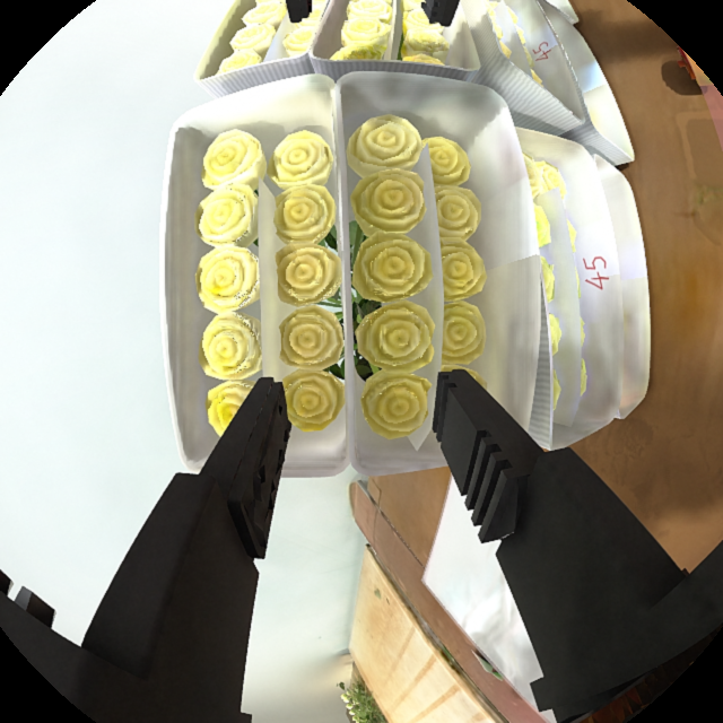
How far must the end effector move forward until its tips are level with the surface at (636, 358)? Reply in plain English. 99 mm.
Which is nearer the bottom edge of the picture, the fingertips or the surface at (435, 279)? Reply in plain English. The fingertips are nearer the bottom of the picture than the surface at (435, 279).
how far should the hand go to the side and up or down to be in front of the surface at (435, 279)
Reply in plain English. You'd go 42 mm right and 19 mm up.
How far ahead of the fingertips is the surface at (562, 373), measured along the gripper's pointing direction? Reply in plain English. The surface at (562, 373): 84 mm.
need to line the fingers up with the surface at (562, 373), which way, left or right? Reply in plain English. Right, no doubt.
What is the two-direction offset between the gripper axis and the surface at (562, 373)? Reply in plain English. It's 136 mm right and 36 mm down in the gripper's frame.
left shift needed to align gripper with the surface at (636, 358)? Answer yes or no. No.
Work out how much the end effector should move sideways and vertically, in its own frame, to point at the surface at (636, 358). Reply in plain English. To line the gripper up with the surface at (636, 358) in its own frame, it should move 242 mm right and 34 mm down.
